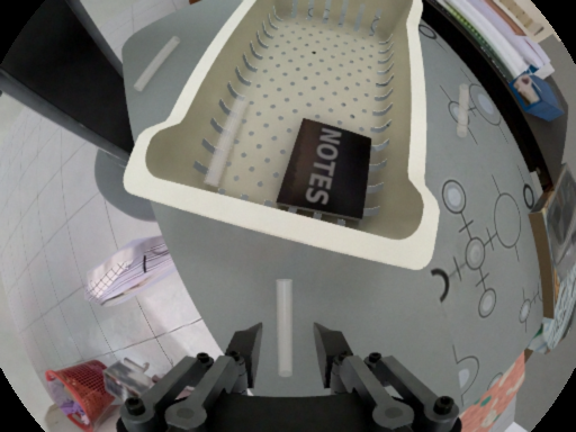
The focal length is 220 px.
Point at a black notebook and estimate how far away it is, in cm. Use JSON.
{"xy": [321, 177], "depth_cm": 17.5}
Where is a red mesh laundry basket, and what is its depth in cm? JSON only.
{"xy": [93, 370], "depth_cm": 70.1}
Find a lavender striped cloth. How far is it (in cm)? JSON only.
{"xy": [138, 268], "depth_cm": 65.5}
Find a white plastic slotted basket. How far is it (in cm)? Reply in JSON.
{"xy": [415, 235], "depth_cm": 10.5}
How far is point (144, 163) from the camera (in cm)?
10.9
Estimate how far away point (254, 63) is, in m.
0.202
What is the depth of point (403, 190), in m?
0.132
